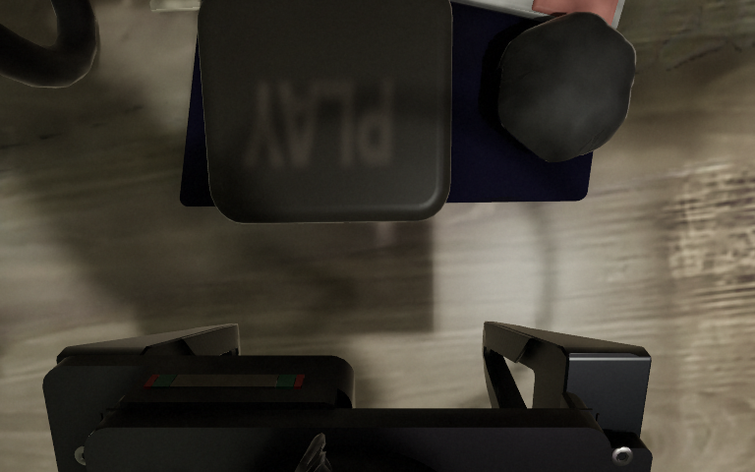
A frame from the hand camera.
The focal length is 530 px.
(1) Would moving the gripper 40 millimeters in its pointing direction leave it still before the spot at pixel (88,29)? True or false?
Solution: true
(2) how far is the spot at pixel (197,79) in front of gripper along the direction its pointing
Solution: Approx. 29 millimeters.
(3) How far is the spot at pixel (493,122) from the fingertips, broken down into sideways, up-down and forward-back?
Solution: The fingertips need to go 52 millimeters to the right, 82 millimeters up and 26 millimeters forward.
(4) in gripper frame, up/down to the spot at pixel (88,29)?
Solution: Moving 121 millimeters up aligns it.
(5) You're looking through the wrist camera. How would you move to aim straight at the spot at pixel (197,79)?
Solution: Roughly 65 millimeters to the left and 99 millimeters up.
(6) Checking alignment with the spot at pixel (88,29): does the arm go left or right?
Solution: I'm going with left.
